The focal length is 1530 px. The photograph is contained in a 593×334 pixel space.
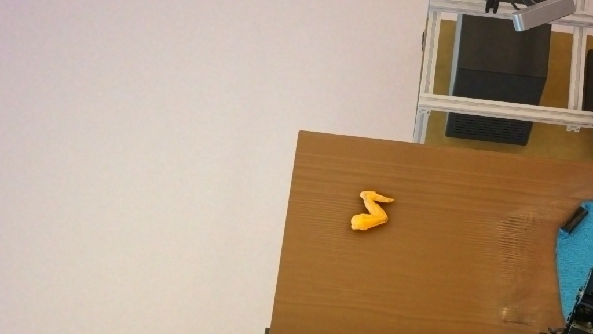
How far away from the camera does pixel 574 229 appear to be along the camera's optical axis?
7.565 ft

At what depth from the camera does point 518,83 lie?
106.85 inches

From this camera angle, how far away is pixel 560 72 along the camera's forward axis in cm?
301.9

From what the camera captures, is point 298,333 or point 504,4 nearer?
point 298,333

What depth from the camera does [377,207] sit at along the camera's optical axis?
7.587 feet

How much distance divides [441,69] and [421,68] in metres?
0.039

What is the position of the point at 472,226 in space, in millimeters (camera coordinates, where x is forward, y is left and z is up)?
(2313, -265, -89)

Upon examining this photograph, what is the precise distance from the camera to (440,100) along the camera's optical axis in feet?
8.065

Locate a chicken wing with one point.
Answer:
[379,216]

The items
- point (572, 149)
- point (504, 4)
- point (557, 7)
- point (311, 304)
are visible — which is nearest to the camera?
point (557, 7)

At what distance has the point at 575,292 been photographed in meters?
2.268

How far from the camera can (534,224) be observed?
2313 mm

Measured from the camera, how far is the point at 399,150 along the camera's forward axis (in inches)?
93.06

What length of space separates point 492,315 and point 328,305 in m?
0.242

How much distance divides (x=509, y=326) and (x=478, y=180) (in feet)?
0.769

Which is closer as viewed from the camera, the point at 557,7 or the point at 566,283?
the point at 557,7

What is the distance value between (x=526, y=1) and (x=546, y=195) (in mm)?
325

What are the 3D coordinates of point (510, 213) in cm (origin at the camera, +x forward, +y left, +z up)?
(232.0, -32.4, -7.0)
